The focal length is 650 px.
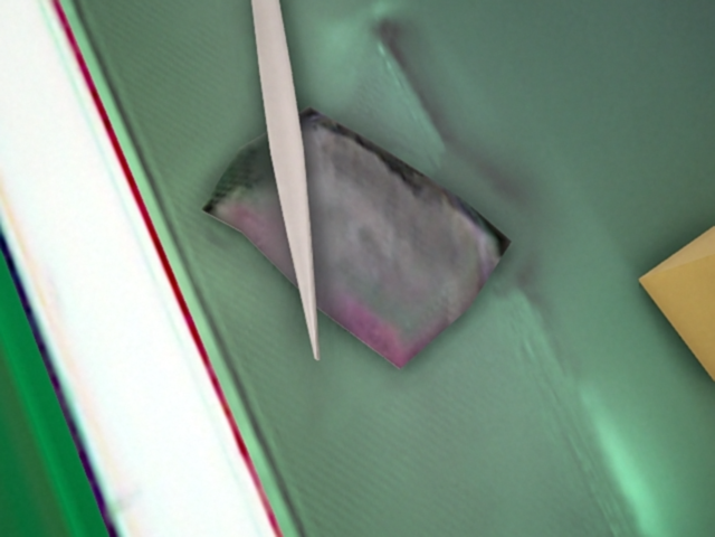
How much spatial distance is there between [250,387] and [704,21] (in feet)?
0.61

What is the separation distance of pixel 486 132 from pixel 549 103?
23 millimetres

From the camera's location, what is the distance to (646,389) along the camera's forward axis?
0.19m

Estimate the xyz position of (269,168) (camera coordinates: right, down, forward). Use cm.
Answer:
(-2.6, -3.0, 19.1)

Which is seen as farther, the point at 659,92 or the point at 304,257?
the point at 659,92

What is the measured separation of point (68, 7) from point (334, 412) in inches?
5.95

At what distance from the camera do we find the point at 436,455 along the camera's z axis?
185mm

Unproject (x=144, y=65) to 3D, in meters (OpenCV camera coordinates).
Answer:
(-0.067, -0.063, 0.202)

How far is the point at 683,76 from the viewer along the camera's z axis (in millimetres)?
208

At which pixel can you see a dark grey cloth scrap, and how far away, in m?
(392, 215), 0.190 m

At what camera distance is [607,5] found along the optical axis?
0.21 meters

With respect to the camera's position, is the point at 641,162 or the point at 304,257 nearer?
the point at 304,257

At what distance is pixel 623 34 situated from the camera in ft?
0.69

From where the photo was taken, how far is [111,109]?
199 millimetres

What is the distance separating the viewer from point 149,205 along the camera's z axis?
194 millimetres

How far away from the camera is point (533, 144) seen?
202 mm

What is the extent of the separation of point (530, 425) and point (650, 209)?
7.6 cm

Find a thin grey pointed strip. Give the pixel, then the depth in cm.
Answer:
(273, 54), 19.7 cm
